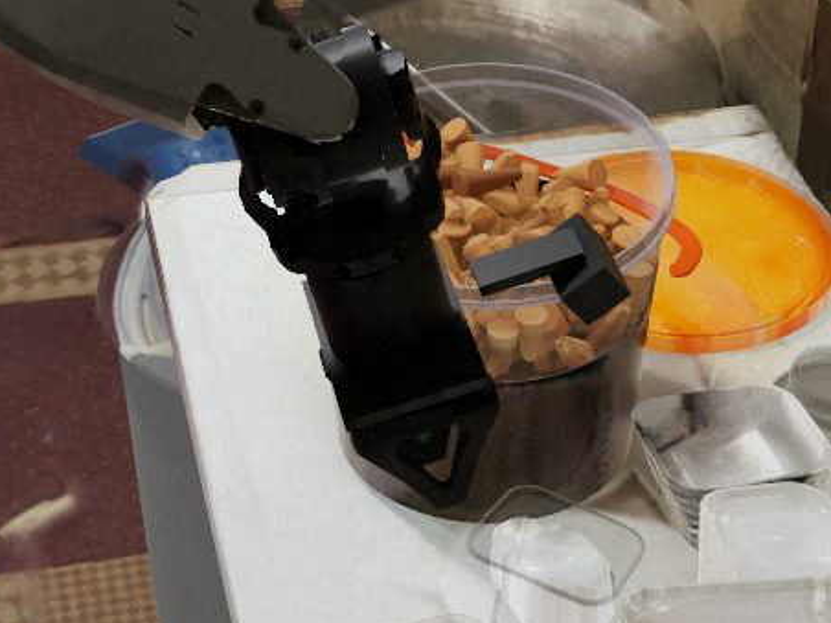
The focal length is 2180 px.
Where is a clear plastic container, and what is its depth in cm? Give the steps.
Pixel: (603, 548)
Edges: (487, 513), (628, 577)
Span in the image = sqrt((628 - 487)^2 + (577 - 513)^2) = 155 px
True span ≈ 8.5 cm
Distance = focal length * true span / span in the image = 2180 * 8.5 / 155 = 119.5 cm
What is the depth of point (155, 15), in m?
0.851
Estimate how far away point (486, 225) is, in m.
1.189
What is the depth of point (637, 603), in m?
1.067
